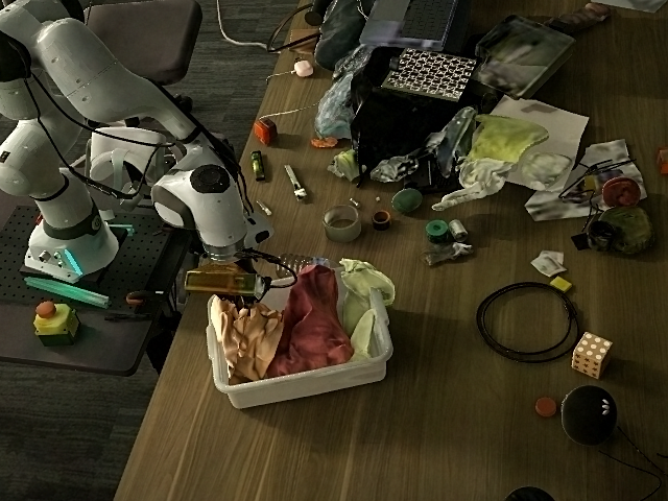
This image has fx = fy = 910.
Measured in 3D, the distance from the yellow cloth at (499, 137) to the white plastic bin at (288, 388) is 84 centimetres.
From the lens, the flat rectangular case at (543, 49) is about 244 centimetres away.
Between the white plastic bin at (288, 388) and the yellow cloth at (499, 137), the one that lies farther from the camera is the yellow cloth.
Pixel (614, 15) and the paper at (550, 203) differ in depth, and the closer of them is the paper at (550, 203).
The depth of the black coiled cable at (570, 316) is 190 centimetres.
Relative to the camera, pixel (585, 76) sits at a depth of 247 centimetres.
